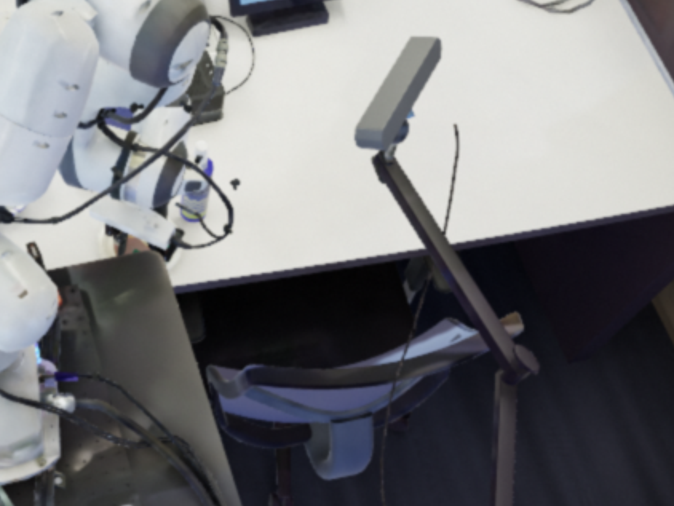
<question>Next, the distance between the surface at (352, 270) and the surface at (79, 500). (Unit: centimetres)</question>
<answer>98 cm</answer>
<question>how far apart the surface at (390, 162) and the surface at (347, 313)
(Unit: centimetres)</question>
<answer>91 cm</answer>
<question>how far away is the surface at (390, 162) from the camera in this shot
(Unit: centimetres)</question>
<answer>117 cm</answer>
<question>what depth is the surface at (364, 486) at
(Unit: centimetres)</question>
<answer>231 cm</answer>
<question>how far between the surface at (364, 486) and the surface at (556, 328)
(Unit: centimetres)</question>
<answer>72 cm</answer>
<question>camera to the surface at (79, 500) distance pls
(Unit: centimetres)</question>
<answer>125 cm</answer>
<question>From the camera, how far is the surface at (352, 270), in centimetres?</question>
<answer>210 cm</answer>
